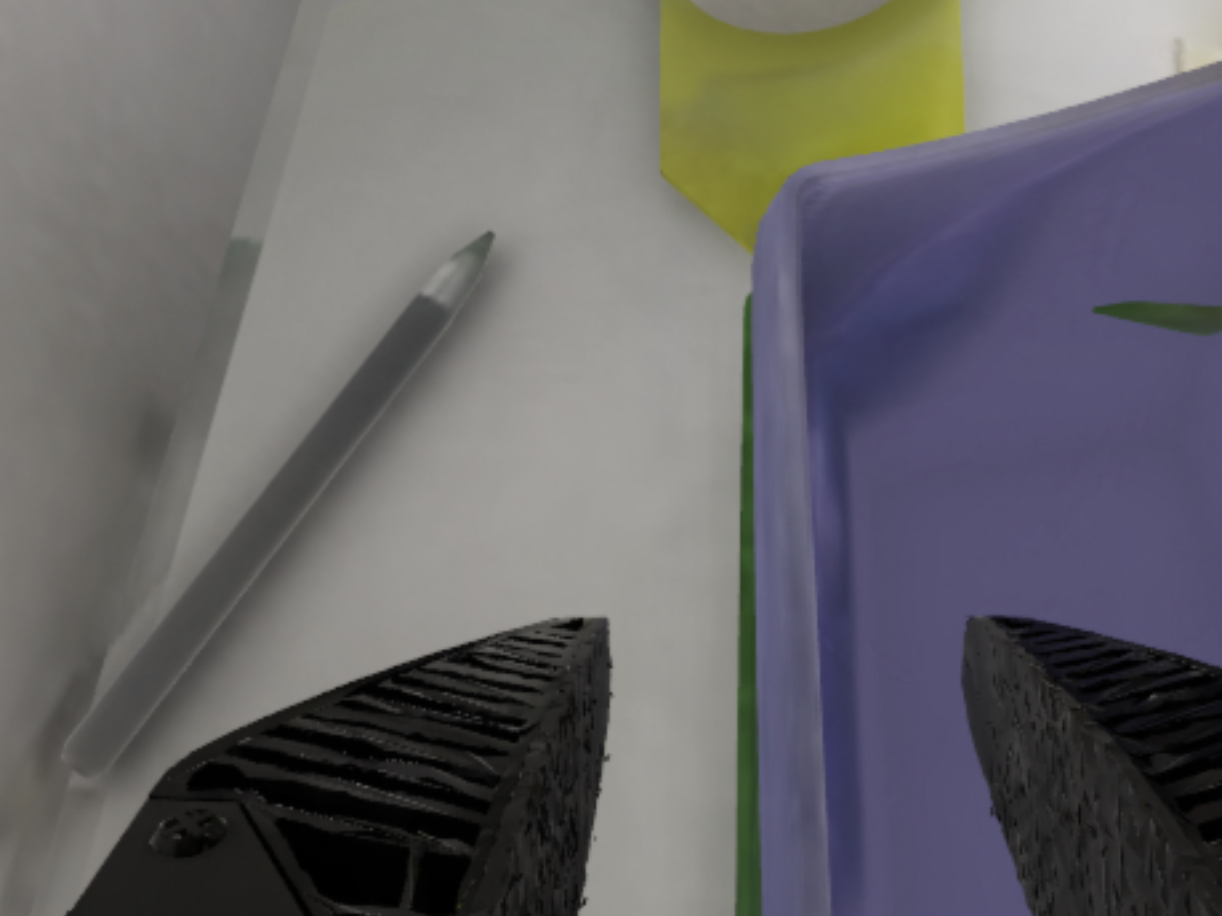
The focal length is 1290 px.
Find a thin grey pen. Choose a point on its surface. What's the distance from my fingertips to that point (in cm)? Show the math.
Where the fingertips would meet: at (786, 651), depth: about 14.1 cm
Thin grey pen: at (459, 280), depth: about 26.6 cm
Ahead = object depth - fingertip depth = 26.6 - 14.1 = 12.5 cm
Right of the fingertips: about -5.9 cm
Down from the fingertips: about -5.1 cm
Distance = sqrt(ahead^2 + right^2 + down^2) = sqrt(12.5^2 + (-5.9)^2 + (-5.1)^2) = 14.7 cm
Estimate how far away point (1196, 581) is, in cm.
21.8
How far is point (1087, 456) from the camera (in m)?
0.23
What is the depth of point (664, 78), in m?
0.28
